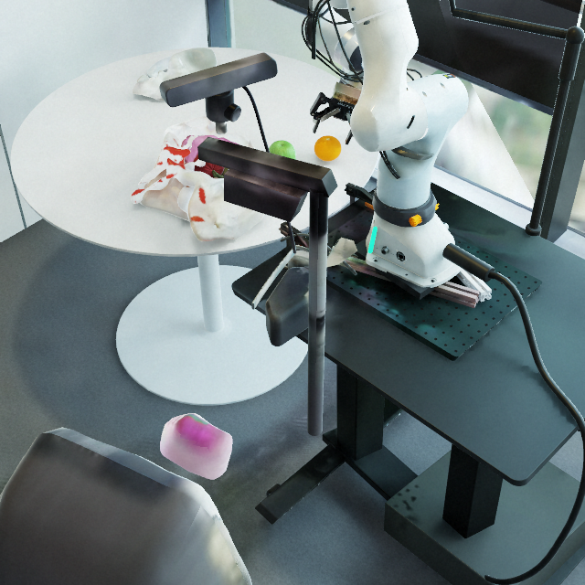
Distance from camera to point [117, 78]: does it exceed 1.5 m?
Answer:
yes
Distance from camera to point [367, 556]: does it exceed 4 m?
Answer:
no
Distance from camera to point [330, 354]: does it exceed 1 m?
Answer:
yes
